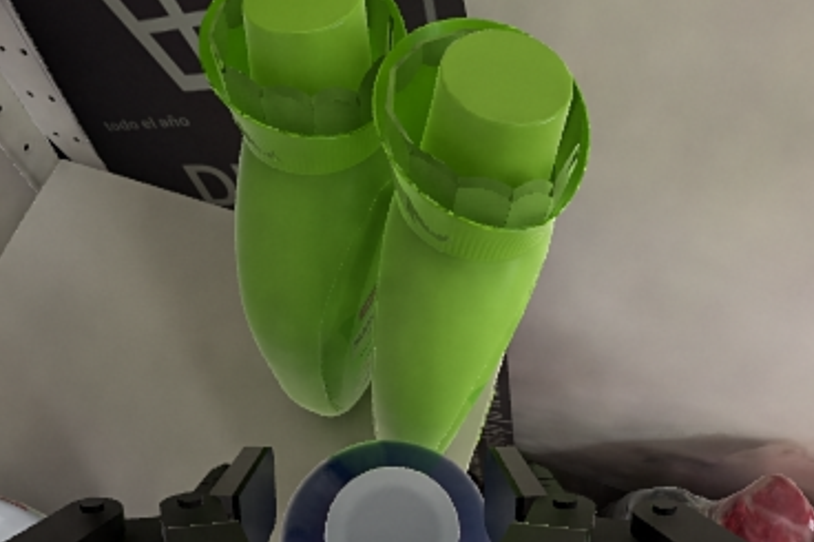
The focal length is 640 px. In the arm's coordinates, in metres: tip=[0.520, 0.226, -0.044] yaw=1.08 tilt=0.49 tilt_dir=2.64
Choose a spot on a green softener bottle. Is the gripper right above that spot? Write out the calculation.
Green softener bottle: at (414, 399)
Spot straight below the gripper: (379, 492)
Error right in the picture: about 0.013 m
Error up in the picture: about 0.044 m
Picture right, in the arm's axes = (cos(yaw), sin(yaw)) = (cos(1.08), sin(1.08)) = (0.471, 0.882)
Picture up, in the arm's axes = (-sin(yaw), cos(yaw)) = (-0.882, 0.471)
Move = error right * picture right + error up * picture up = 0.013 * (0.471, 0.882) + 0.044 * (-0.882, 0.471) = (-0.033, 0.032) m
New position = tip + move = (0.520, 0.226) + (-0.033, 0.032) = (0.487, 0.258) m
Length of the move = sqrt((-0.033)^2 + 0.032^2) = 0.046 m
Lined up (within 0.02 m)? 0.046 >= 0.02, so no
